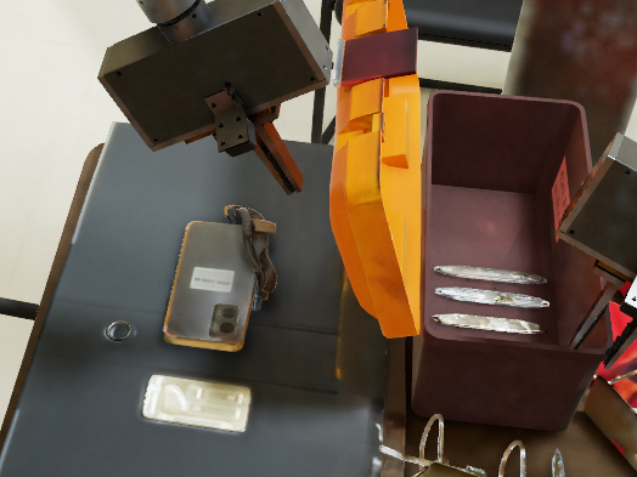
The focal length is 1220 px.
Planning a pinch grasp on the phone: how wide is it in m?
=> Somewhere near 0.10 meters.
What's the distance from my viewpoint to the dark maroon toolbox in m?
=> That's 1.36 meters.
